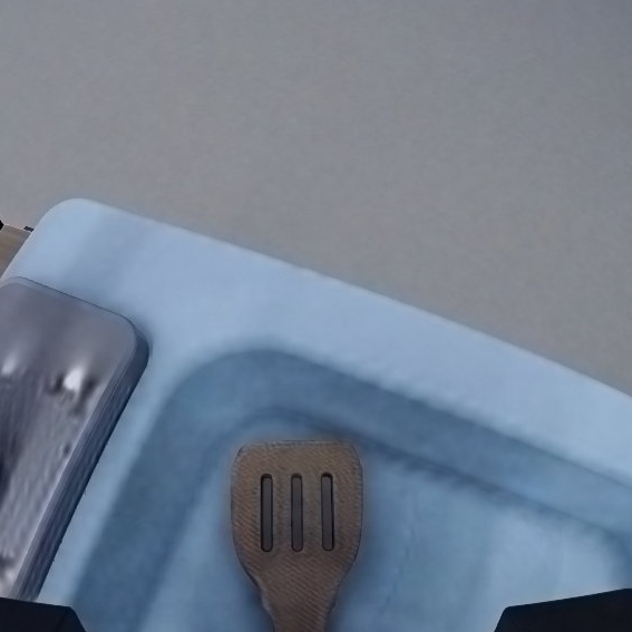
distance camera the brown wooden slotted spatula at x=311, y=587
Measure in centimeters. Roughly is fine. 14 cm
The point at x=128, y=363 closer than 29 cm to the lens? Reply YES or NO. YES
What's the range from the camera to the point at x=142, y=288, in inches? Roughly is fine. 5 in
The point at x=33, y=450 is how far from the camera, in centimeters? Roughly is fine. 10 cm
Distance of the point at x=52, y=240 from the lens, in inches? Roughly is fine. 6 in
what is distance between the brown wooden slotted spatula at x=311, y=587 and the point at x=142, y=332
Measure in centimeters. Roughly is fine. 9 cm
